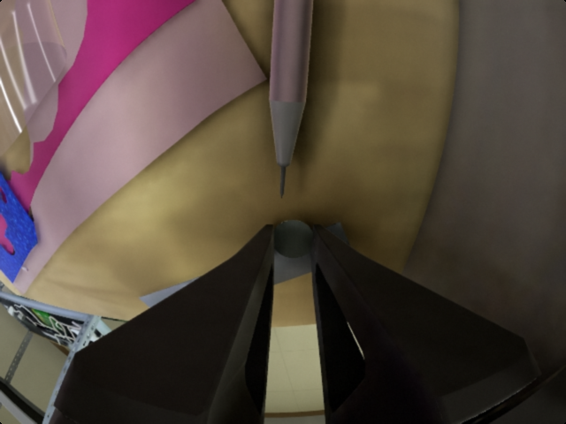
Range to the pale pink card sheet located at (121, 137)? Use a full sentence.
Looking through the camera, the pale pink card sheet located at (121, 137) is about 68 millimeters away.
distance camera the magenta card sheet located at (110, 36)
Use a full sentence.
The picture puts the magenta card sheet located at (110, 36) at a depth of 48 millimeters.
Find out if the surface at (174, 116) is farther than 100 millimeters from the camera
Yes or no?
No
